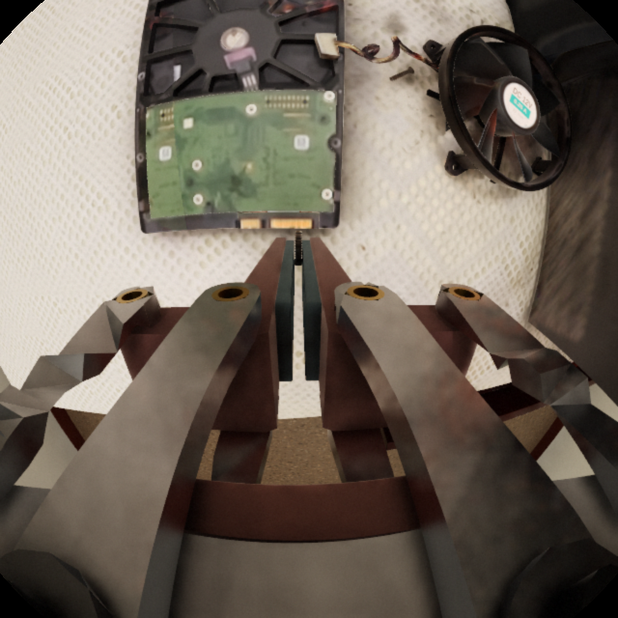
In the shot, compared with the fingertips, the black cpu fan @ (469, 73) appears higher.
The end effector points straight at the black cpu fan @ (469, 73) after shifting 0.091 metres right and 0.103 metres up.
